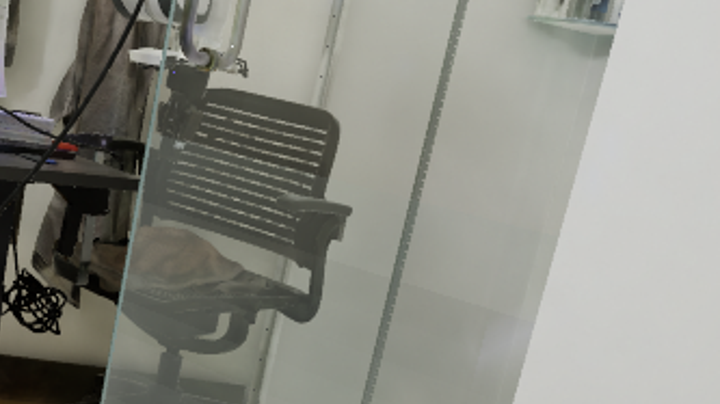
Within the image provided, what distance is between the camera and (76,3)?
6.831 feet

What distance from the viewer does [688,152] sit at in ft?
2.22

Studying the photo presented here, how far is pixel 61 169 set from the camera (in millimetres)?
1222

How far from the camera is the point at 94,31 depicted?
2009mm

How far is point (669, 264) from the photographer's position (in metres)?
0.67

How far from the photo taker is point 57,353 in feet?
7.22

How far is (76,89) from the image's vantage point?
2069 millimetres

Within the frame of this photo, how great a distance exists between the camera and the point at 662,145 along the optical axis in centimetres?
70.6

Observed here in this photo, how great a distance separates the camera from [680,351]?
0.64 m
